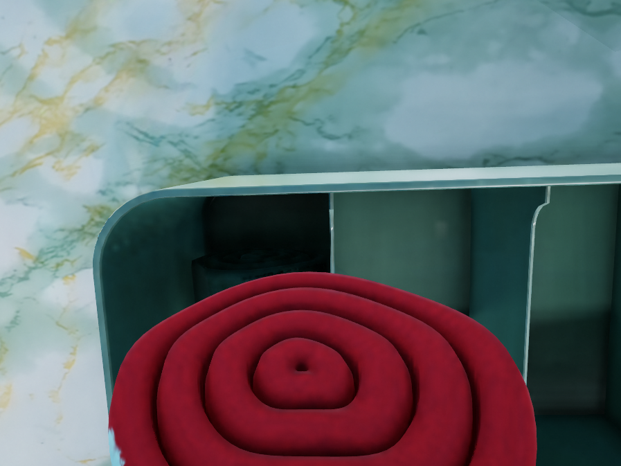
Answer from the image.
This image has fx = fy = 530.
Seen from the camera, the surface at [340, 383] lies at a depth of 6.2 cm.
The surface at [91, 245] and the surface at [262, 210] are 7.8 cm apart.
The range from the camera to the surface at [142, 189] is 22.8 cm.
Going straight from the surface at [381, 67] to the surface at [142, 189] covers 11.2 cm.
